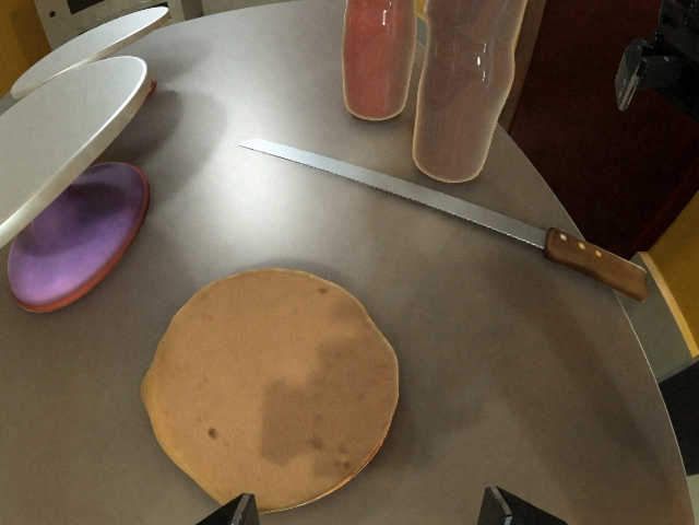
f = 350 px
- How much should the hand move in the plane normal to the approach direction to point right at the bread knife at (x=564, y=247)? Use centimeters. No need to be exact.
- 18 centimeters to the right, then 12 centimeters up
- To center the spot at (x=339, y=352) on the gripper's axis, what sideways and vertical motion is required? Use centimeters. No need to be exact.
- 2 centimeters to the left, then 6 centimeters up
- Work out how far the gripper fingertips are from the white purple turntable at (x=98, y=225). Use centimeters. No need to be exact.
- 33 centimeters
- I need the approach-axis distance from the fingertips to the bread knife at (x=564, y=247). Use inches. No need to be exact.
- 5 inches
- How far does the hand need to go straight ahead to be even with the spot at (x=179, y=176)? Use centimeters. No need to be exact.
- 21 centimeters
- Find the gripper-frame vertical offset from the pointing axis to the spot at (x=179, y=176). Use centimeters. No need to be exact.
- 21 centimeters up
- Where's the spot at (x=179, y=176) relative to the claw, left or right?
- left
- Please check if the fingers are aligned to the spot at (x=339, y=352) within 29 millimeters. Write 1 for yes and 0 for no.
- 0
